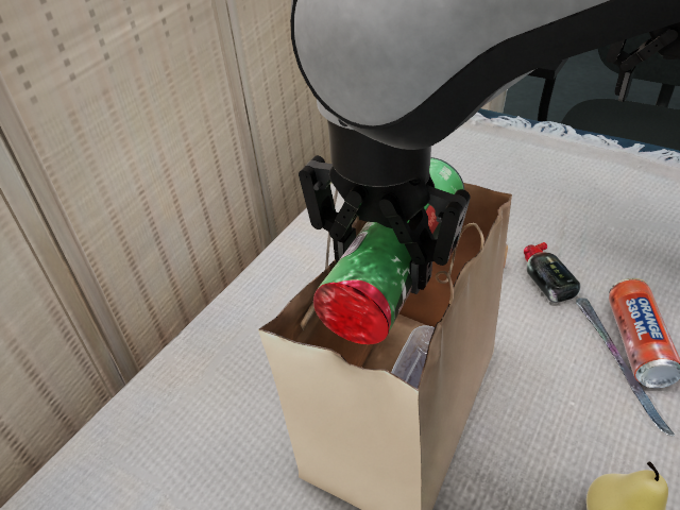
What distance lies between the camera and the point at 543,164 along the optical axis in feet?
3.71

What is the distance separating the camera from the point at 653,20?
16.6 cm

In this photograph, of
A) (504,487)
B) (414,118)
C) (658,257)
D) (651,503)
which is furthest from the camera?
(658,257)

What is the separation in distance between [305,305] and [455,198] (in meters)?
0.18

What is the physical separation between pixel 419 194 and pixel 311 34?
0.21m

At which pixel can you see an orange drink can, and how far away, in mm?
(646, 337), 731 mm

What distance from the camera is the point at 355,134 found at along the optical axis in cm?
38.5

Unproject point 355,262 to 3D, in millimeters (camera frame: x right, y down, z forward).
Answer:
(12, 6, 465)

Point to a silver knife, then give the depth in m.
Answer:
[584,309], 0.838 m

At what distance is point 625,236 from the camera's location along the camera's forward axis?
958mm

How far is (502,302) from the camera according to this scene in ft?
2.84

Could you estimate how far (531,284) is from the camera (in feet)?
2.92

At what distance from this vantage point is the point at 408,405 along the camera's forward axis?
45.7 cm

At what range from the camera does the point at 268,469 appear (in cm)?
68.8

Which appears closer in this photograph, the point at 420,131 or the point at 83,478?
the point at 420,131

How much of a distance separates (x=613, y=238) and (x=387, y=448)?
0.63 m

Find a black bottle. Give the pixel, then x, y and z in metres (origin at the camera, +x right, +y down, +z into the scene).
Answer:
(553, 276), at (0.313, 0.032, 0.850)

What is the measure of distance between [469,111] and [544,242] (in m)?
0.75

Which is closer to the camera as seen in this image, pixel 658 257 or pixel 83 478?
pixel 83 478

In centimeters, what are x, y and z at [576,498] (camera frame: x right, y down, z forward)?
(26.1, 27.0, 63.9)

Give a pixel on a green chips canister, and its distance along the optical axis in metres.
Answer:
(354, 284), 0.446 metres
